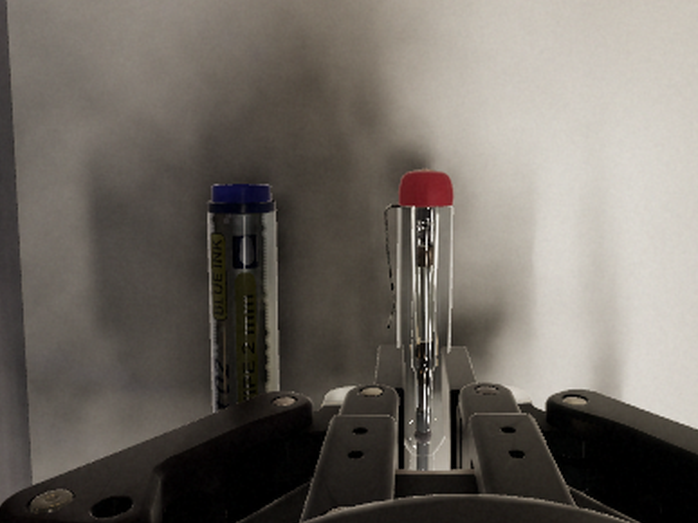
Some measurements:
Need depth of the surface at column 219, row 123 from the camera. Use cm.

19 cm

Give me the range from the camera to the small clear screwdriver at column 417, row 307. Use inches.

7 in

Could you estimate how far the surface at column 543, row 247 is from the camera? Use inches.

7 in

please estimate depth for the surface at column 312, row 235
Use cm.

19 cm

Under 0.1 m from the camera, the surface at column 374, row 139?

nope

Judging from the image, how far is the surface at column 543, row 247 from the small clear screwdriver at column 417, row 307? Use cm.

5 cm

